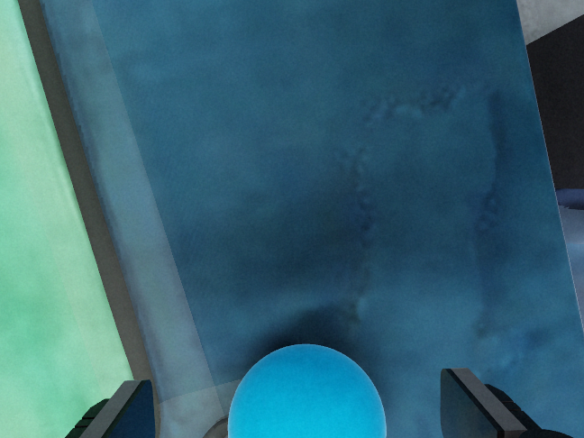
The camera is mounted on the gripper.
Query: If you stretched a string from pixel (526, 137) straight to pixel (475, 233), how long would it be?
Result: 4.9 cm.
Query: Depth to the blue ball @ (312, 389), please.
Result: 16.3 cm.
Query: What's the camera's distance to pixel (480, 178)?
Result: 21.2 cm.
